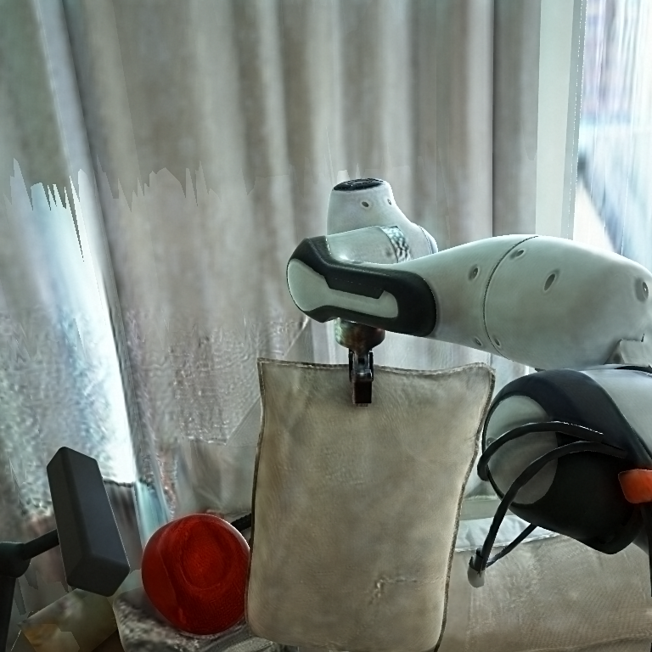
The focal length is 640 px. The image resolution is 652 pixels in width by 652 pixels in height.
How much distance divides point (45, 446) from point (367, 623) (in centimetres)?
78.4

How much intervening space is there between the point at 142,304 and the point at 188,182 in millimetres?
271

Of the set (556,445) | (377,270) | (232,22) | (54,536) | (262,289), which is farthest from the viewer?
(262,289)

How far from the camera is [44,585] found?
5.034 ft

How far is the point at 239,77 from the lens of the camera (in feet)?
3.935

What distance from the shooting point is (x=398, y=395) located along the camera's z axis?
958 mm

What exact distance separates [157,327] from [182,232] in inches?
8.43

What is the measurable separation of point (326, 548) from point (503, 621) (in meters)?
0.486

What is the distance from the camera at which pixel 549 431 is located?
37.4cm

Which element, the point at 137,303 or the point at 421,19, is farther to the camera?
the point at 137,303

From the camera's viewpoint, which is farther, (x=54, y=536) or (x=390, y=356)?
(x=390, y=356)

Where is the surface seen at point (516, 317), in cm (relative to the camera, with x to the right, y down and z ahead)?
(14.7, -0.7, 49.8)

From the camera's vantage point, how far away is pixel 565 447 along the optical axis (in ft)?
1.220

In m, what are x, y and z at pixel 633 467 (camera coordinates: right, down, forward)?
(0.176, 0.081, 0.369)

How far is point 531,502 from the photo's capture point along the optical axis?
1.308 feet

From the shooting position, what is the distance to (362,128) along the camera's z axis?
1.238m

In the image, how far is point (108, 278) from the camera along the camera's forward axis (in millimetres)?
1310
